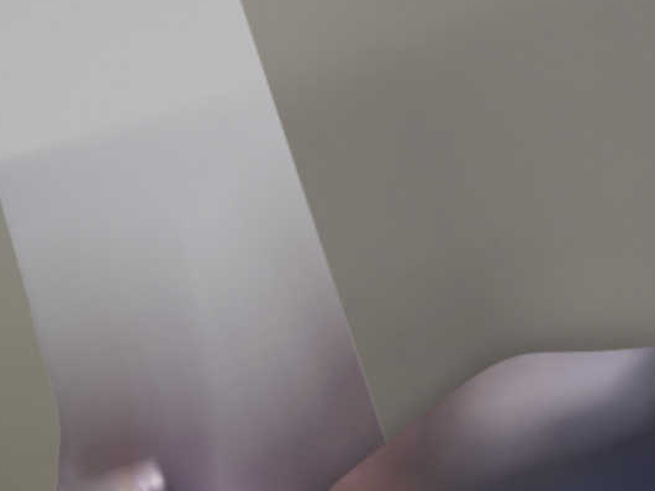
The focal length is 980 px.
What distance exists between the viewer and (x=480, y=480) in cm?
32.4

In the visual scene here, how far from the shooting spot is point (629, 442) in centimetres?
31.5

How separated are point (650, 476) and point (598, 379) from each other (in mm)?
34

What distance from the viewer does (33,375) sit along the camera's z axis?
0.362 m

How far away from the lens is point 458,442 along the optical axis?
0.329 metres

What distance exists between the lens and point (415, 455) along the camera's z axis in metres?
0.333

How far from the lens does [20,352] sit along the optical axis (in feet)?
1.175

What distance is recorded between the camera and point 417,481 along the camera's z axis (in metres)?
0.331

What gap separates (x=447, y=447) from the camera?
1.083 feet

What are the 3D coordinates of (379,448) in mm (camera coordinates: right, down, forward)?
(18, 70, 338)

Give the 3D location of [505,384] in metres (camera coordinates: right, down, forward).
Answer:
(0.059, 0.047, 0.330)

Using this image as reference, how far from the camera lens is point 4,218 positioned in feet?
1.259

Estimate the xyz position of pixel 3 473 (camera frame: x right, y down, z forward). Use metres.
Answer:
(-0.106, 0.075, 0.318)
